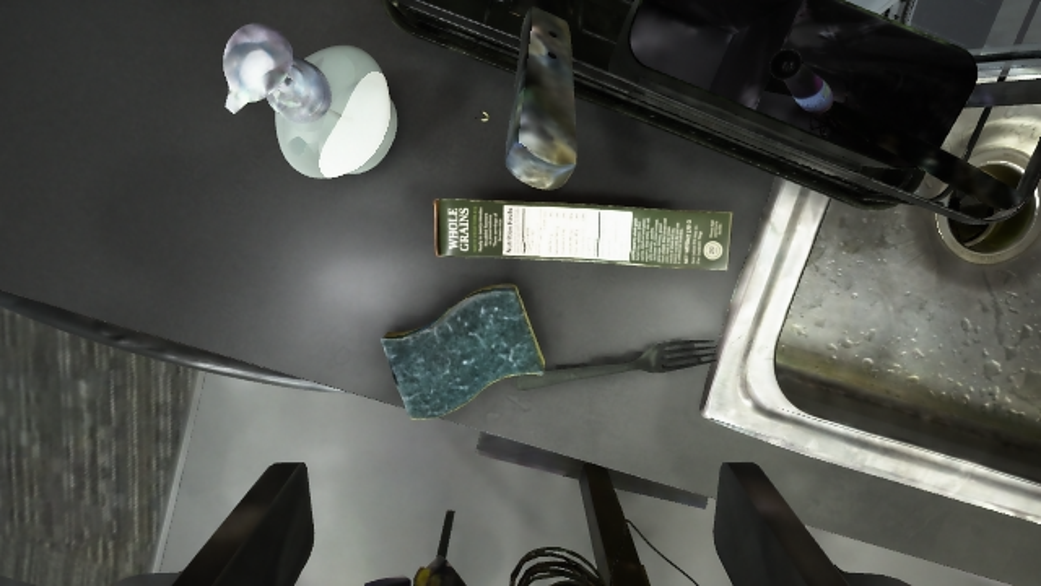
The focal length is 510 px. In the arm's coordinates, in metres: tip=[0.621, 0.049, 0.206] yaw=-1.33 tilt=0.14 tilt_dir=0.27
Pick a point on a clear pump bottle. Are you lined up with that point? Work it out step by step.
Clear pump bottle: pixel (358, 93)
Going straight down, the gripper lands at: (520, 309)
Offset right in the image ≈ -0.095 m
Offset up in the image ≈ 0.136 m
Image right, in the arm's axes = (cos(yaw), sin(yaw)) = (cos(-1.33), sin(-1.33)) = (0.238, -0.971)
Image up, in the arm's axes = (-sin(yaw), cos(yaw)) = (0.971, 0.238)
Move = offset right · image right + offset up · image up = -0.095 · (0.238, -0.971) + 0.136 · (0.971, 0.238) = (0.109, 0.125) m
Goal = tip + move = (0.621, 0.049) + (0.109, 0.125) = (0.730, 0.174) m
Length of the move = √(0.109² + 0.125²) = 0.166 m
Lined up (within 0.02 m)? 0.166 ≥ 0.02, so no
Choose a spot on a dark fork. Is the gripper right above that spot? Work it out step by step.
Dark fork: pixel (653, 358)
Going straight down, the gripper lands at: (520, 309)
Offset right in the image ≈ 0.104 m
Offset up in the image ≈ -0.042 m
Image right, in the arm's axes = (cos(yaw), sin(yaw)) = (cos(-1.33), sin(-1.33)) = (0.238, -0.971)
Image up, in the arm's axes = (-sin(yaw), cos(yaw)) = (0.971, 0.238)
Move = offset right · image right + offset up · image up = 0.104 · (0.238, -0.971) + (-0.042) · (0.971, 0.238) = (-0.016, -0.111) m
Goal = tip + move = (0.621, 0.049) + (-0.016, -0.111) = (0.605, -0.062) m
Length of the move = √((-0.016)² + (-0.111)²) = 0.112 m
Lined up (within 0.02 m)? 0.112 ≥ 0.02, so no
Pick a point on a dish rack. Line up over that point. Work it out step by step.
Dish rack: pixel (905, 197)
Going straight down, the gripper lands at: (520, 309)
Offset right in the image ≈ 0.202 m
Offset up in the image ≈ 0.075 m
Image right, in the arm's axes = (cos(yaw), sin(yaw)) = (cos(-1.33), sin(-1.33)) = (0.238, -0.971)
Image up, in the arm's axes = (-sin(yaw), cos(yaw)) = (0.971, 0.238)
Move = offset right · image right + offset up · image up = 0.202 · (0.238, -0.971) + 0.075 · (0.971, 0.238) = (0.121, -0.178) m
Goal = tip + move = (0.621, 0.049) + (0.121, -0.178) = (0.742, -0.129) m
Length of the move = √(0.121² + (-0.178)²) = 0.215 m
Lined up already (within 0.02 m)? 0.215 ≥ 0.02, so no
